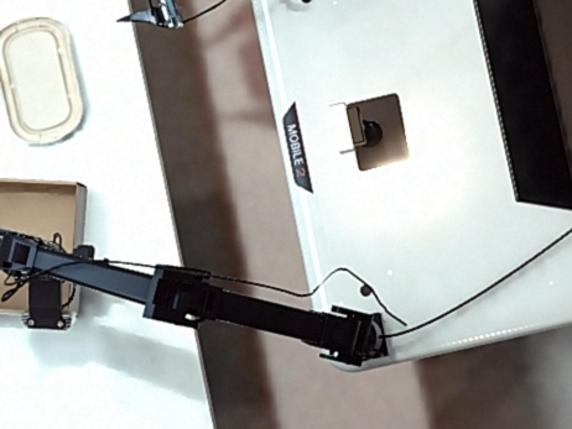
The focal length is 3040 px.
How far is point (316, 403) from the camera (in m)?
5.384
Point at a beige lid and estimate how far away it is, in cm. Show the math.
Position in the image: (29, 94)
Edges: (25, 16), (50, 141)
Apparent size = sqrt((50 - 25)**2 + (141 - 16)**2) = 127 px
Actual size ~ 20.3 cm
Distance = focal length * actual size / apparent size = 3040 * 20.3 / 127 = 485.9 cm
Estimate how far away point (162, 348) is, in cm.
467.0
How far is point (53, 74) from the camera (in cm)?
474.9
